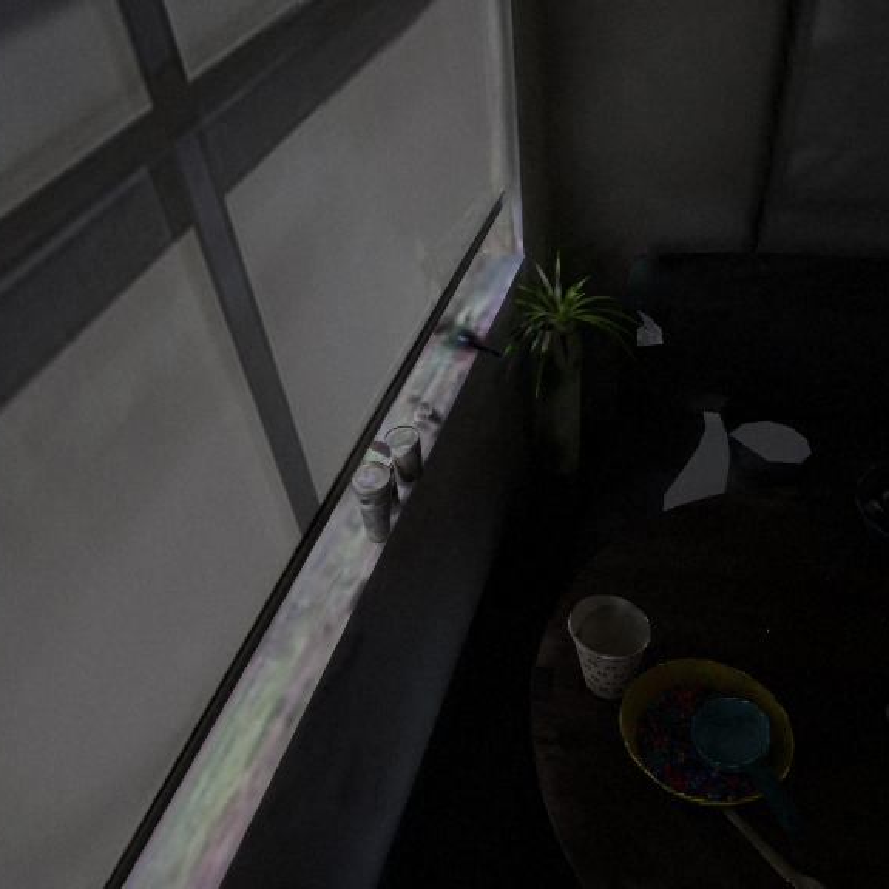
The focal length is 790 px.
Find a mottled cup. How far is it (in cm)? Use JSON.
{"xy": [369, 500], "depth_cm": 141.8}
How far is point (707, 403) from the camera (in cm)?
230.5
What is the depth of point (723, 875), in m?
0.825
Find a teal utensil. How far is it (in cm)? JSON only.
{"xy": [732, 729], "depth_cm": 89.6}
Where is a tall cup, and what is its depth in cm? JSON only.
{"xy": [616, 647], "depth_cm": 101.3}
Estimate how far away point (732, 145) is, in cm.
212.7
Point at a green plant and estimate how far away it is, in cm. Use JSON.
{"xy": [557, 368], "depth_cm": 223.0}
